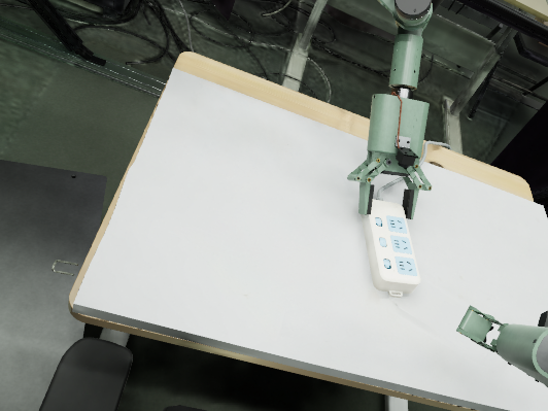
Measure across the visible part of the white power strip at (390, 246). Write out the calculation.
True size ≈ 7.6 cm
Edges: (367, 252), (411, 241)
Apparent size = √((411 - 367)² + (252 - 241)²) = 45 px
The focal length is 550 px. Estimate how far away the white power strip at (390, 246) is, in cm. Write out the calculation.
Distance from the camera = focal length · true size / apparent size = 550 · 7.6 / 45 = 92.9 cm
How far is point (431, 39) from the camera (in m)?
2.32
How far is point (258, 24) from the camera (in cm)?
242.1
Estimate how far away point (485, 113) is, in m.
2.75
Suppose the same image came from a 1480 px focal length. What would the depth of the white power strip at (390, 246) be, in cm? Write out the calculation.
Distance from the camera = focal length · true size / apparent size = 1480 · 7.6 / 45 = 250.0 cm
